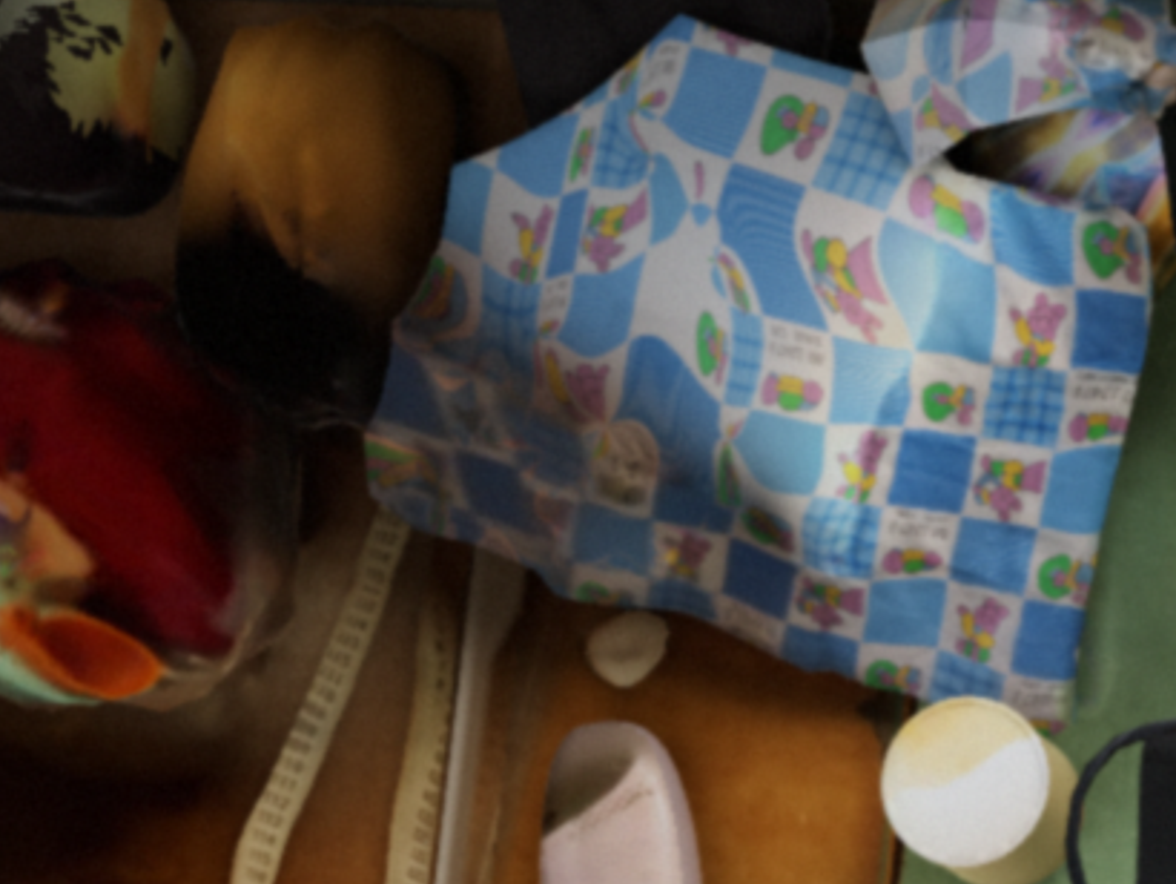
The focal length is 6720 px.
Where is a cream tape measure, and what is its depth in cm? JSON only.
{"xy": [417, 848], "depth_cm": 351.2}
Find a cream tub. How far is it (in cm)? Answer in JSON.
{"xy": [962, 796], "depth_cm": 333.2}
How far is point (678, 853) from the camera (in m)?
3.439
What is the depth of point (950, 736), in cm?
334.1
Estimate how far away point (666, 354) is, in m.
3.380
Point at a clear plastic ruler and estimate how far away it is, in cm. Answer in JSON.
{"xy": [466, 773], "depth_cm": 351.8}
